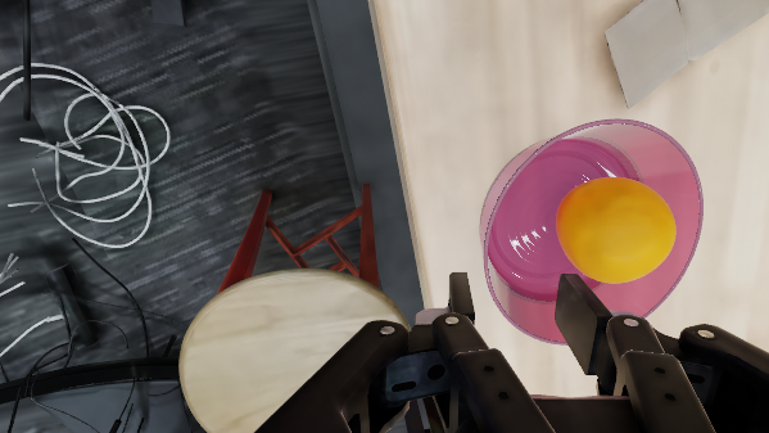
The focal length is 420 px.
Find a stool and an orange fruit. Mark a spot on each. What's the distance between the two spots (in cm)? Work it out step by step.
Stool: pixel (259, 335), depth ≈ 58.4 cm
Orange fruit: pixel (596, 239), depth ≈ 21.2 cm
Difference across the image ≈ 33.9 cm
Depth difference = 58.4 − 21.2 = 37.2 cm
Distance = √(difference across the image² + depth difference²) = √(33.9² + 37.2²) = 50.3 cm
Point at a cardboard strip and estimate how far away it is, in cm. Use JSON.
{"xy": [645, 52], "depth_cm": 22.1}
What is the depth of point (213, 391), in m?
0.606
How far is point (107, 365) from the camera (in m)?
1.066
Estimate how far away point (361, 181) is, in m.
1.227
